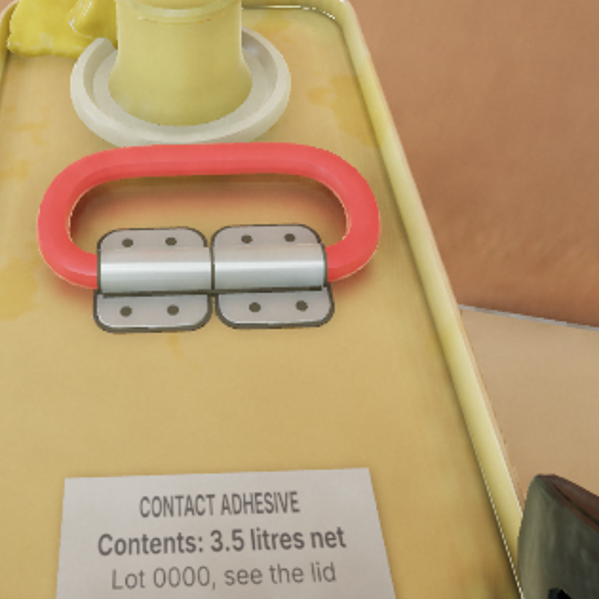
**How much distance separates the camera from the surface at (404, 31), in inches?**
12.8 inches

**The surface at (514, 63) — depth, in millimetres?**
334 millimetres

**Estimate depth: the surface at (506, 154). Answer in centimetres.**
37.4 centimetres

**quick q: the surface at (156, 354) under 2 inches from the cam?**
no

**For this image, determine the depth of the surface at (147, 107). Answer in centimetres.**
16.0 centimetres

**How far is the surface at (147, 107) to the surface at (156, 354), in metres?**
0.060 metres

